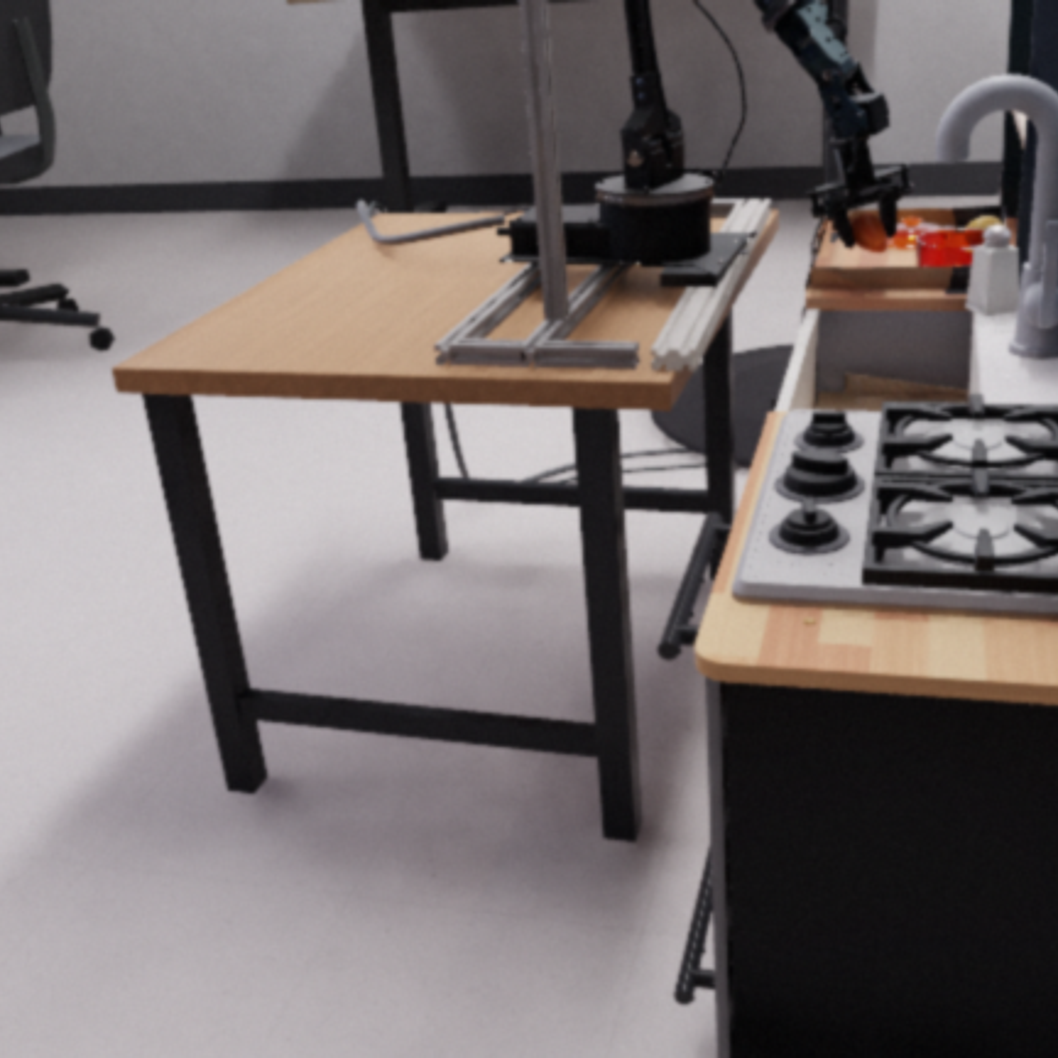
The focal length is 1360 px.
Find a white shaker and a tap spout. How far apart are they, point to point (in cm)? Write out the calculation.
White shaker: pixel (995, 265), depth ≈ 123.4 cm
Tap spout: pixel (1049, 182), depth ≈ 108.4 cm
Offset in the image plane ≈ 3.8 cm
Depth offset = 123.4 − 108.4 = 15.0 cm
Distance = √(offset in the image plane² + depth offset²) = √(3.8² + 15.0²) = 15.5 cm
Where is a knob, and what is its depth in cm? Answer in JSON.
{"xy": [841, 476], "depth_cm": 88.4}
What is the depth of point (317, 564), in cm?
210.3
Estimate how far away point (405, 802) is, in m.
1.527
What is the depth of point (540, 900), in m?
1.362
